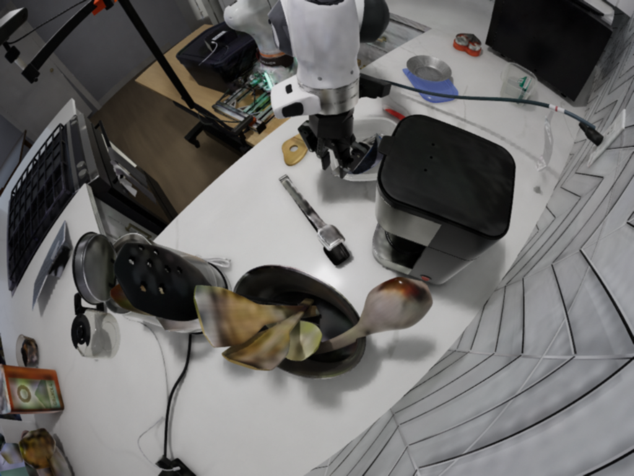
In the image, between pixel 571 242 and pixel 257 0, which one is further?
pixel 257 0

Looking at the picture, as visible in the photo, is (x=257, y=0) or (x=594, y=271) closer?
(x=594, y=271)

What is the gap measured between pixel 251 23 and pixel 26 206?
1.314m

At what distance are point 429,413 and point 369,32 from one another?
1.737ft

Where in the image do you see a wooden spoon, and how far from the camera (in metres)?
(396, 295), 0.279 metres

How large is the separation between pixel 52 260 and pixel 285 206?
793 millimetres

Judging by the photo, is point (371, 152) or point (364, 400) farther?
point (371, 152)

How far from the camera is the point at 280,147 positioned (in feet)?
2.155

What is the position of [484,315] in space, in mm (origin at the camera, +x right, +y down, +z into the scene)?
(292, 134, 412)

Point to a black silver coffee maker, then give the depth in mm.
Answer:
(421,232), 317 mm

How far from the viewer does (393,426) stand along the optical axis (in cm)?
33.6

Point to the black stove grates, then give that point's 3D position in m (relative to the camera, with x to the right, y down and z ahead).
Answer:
(20, 238), at (-1.321, 0.001, 0.731)

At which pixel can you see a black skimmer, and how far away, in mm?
(171,308), 219 mm

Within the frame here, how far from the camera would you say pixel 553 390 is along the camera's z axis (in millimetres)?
125

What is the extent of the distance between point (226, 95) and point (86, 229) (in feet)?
2.515

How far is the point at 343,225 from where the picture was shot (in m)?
0.559

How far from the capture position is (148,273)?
0.698 ft

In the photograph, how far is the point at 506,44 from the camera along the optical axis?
617 millimetres

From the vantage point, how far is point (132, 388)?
49.9 cm

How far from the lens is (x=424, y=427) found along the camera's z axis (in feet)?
0.843

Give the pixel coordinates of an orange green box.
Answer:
[46, 395]

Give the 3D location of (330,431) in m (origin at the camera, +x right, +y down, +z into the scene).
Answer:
(0.025, 0.354, 0.423)
